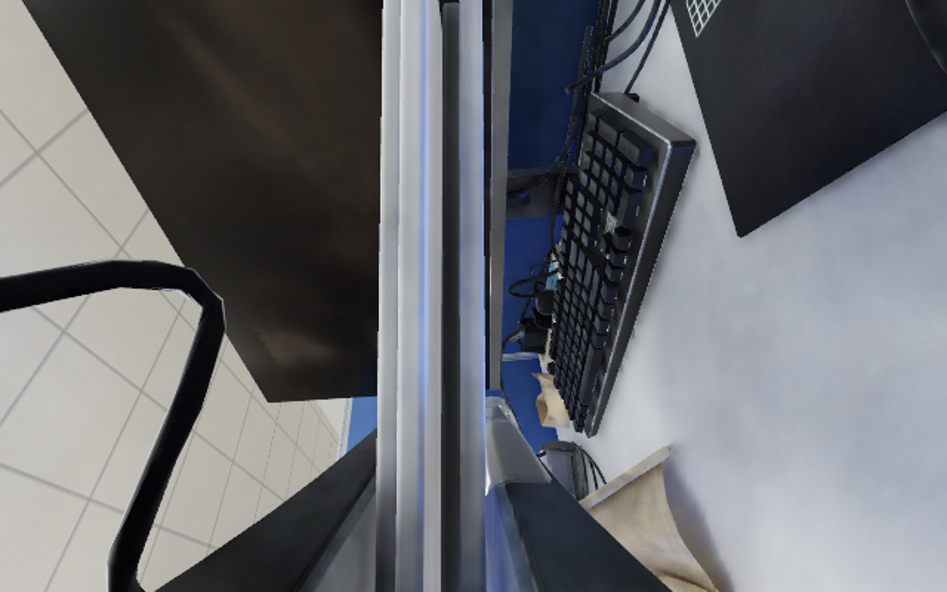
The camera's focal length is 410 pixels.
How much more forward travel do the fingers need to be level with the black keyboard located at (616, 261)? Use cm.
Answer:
I'd say 29 centimeters.
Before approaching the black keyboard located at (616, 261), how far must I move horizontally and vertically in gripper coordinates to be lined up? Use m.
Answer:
Move 0.14 meters to the right and 0.03 meters down.
